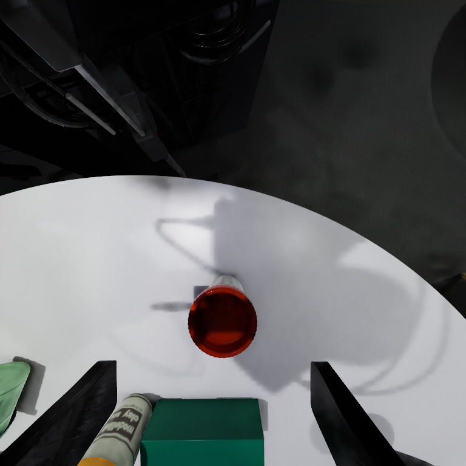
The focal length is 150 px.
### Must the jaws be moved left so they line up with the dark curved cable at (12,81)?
Yes.

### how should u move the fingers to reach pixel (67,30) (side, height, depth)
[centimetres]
8.3 cm left; 17.6 cm up; 0.5 cm forward.

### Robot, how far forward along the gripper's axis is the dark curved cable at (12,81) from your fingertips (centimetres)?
2.2 cm.

